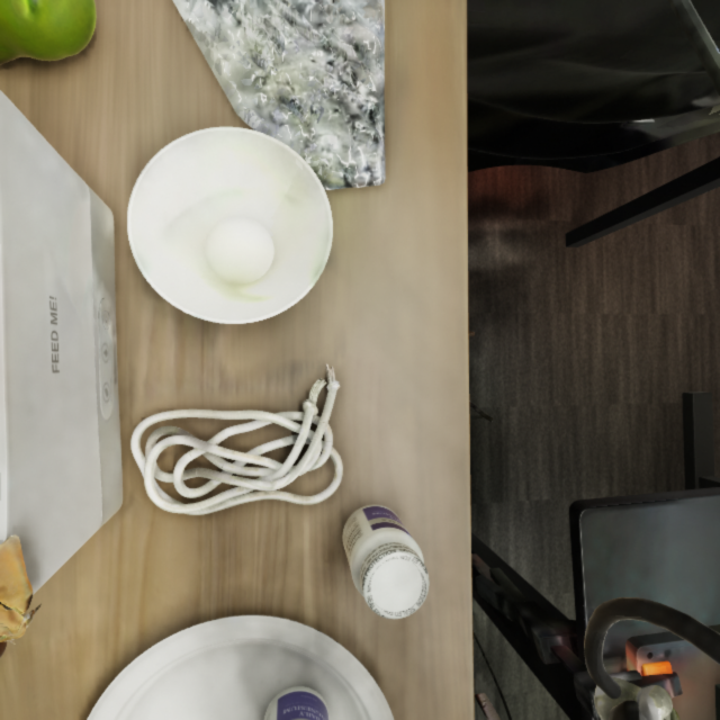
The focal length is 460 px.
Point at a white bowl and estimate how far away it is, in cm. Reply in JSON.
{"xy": [258, 244], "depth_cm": 33.4}
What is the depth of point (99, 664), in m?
0.318
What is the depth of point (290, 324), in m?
0.341
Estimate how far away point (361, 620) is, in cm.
34.4
